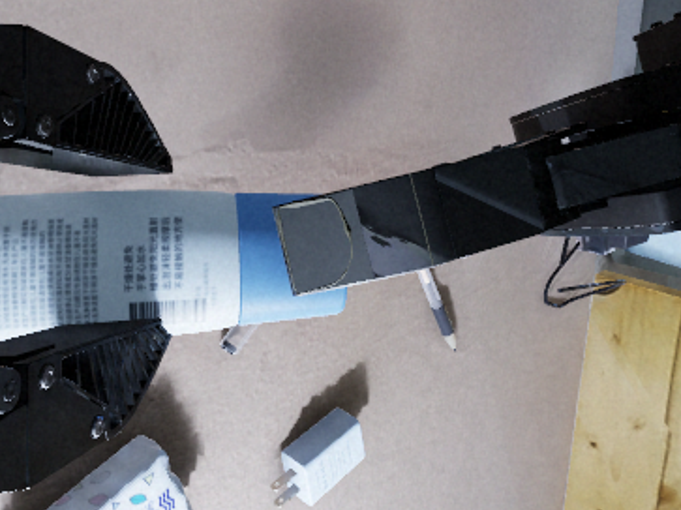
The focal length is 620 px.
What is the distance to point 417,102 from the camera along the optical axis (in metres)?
0.406

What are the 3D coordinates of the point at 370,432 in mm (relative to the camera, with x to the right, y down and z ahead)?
(22, 124, 460)

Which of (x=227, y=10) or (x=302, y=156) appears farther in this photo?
(x=302, y=156)

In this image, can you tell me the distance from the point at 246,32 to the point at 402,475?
0.359m

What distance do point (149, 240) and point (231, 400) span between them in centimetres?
19.9

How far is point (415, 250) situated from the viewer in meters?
0.164

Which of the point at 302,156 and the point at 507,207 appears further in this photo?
the point at 302,156

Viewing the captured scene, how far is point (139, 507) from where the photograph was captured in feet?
0.989

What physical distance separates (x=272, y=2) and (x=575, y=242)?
17.36 inches

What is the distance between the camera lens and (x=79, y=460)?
0.302 m

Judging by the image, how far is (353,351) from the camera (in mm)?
424

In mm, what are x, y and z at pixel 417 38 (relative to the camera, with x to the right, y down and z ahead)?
(51, -142, 390)

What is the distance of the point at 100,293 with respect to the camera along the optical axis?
177 millimetres

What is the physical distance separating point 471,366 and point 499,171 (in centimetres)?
39.5

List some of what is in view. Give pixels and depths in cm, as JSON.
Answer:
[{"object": "white wall charger", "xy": [308, 462], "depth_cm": 38.4}]

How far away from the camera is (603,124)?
0.207 metres

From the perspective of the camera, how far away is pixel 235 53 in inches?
11.81

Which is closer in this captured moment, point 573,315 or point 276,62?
point 276,62
